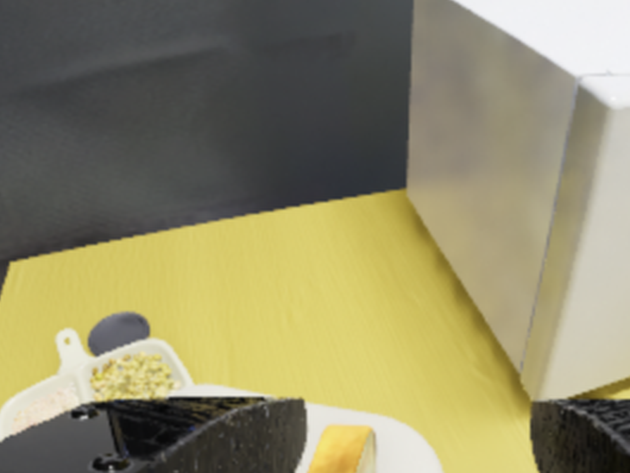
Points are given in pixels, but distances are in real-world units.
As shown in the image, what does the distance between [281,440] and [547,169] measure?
10.60 inches

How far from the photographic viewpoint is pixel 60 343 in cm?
47.9

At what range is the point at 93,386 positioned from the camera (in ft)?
1.453

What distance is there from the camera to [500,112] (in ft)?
1.234

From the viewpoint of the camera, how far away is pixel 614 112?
260 mm

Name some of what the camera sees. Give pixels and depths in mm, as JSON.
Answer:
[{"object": "white microwave", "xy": [607, 143], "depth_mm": 270}]

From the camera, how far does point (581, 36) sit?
0.338 metres

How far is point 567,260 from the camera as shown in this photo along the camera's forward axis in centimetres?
32.1

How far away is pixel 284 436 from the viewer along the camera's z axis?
0.115 m

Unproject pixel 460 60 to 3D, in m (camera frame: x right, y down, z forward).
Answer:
(0.105, -0.133, 0.426)

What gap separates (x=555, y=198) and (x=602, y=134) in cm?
6.3

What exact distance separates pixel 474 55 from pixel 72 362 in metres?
0.391

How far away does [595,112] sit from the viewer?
0.270 metres

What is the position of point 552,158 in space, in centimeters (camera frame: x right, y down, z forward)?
(13.4, -4.6, 32.0)

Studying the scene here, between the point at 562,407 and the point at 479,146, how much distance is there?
348mm
